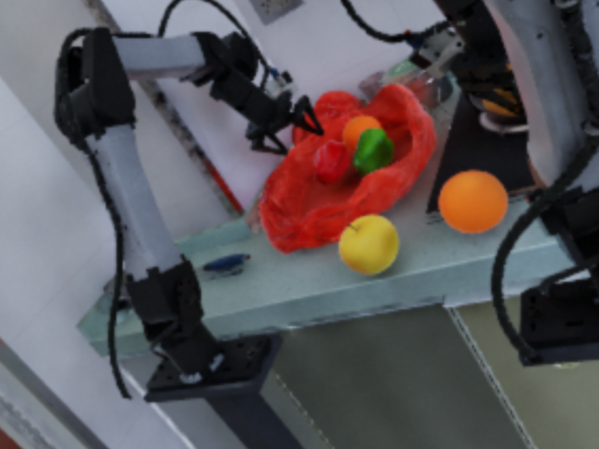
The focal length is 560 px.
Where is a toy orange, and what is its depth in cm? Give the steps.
Location: (479, 212)
Endpoints: (438, 202), (507, 202)
Size in the image = 507 - 438 = 69 px
Physical size ~ 7.8 cm
Distance from the camera = focal length * physical size / size in the image = 560 * 7.8 / 69 = 63.3 cm
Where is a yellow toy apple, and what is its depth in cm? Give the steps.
Location: (365, 250)
Endpoints: (338, 245), (397, 245)
Size in the image = 397 - 338 = 59 px
Physical size ~ 7.4 cm
Distance from the camera = focal length * physical size / size in the image = 560 * 7.4 / 59 = 70.2 cm
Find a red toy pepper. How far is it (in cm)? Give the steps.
Location: (337, 157)
Endpoints: (315, 177), (346, 146)
Size in the image = sqrt((346 - 315)**2 + (177 - 146)**2) = 44 px
Physical size ~ 8.4 cm
Distance from the camera = focal length * physical size / size in the image = 560 * 8.4 / 44 = 106.9 cm
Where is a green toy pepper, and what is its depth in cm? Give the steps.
Location: (373, 145)
Endpoints: (353, 159), (391, 140)
Size in the image = sqrt((391 - 353)**2 + (159 - 140)**2) = 42 px
Physical size ~ 7.3 cm
Distance from the camera = focal length * physical size / size in the image = 560 * 7.3 / 42 = 97.3 cm
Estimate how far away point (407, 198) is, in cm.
86.6
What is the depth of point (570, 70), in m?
0.329
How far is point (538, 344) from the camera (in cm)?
48.5
